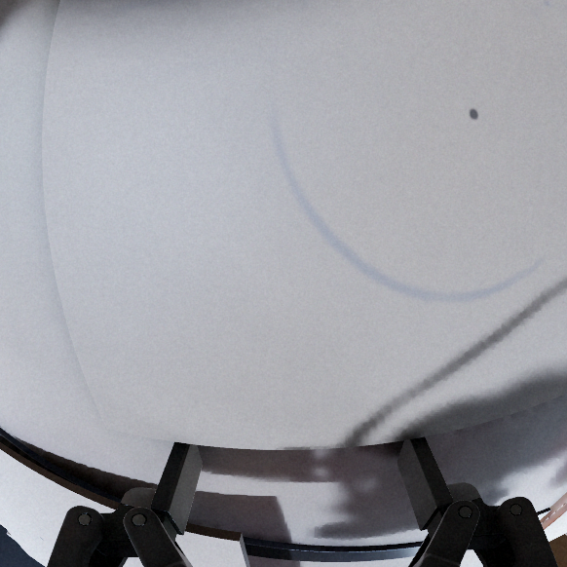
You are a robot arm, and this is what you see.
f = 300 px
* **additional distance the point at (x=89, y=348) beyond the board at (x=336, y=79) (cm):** 2.8
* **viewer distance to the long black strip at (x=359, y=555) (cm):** 15.4
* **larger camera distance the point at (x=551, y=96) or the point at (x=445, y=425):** point at (x=445, y=425)
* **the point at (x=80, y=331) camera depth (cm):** 8.7
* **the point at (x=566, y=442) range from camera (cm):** 12.9
